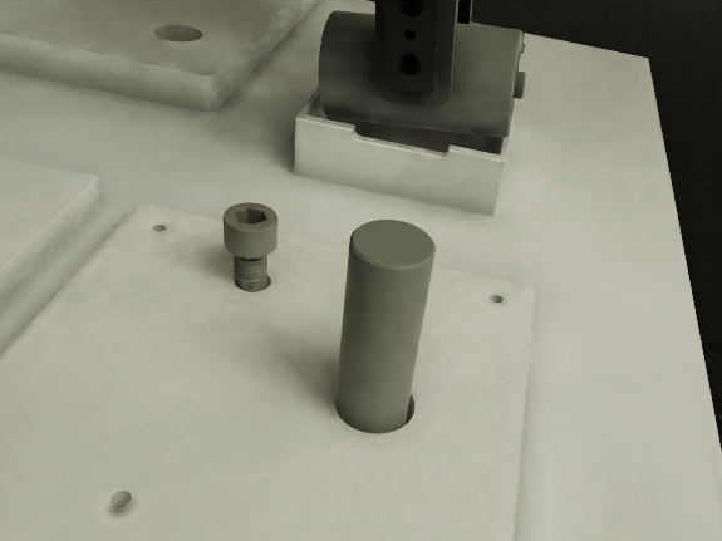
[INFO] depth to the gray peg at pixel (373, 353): 0.148 m
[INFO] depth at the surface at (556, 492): 0.160 m
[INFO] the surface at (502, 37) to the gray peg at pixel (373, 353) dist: 0.125 m
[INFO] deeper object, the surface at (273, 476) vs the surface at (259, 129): the surface at (259, 129)
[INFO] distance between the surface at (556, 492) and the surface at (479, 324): 0.047 m
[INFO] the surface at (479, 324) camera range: 0.191 m
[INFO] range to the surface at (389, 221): 0.147 m
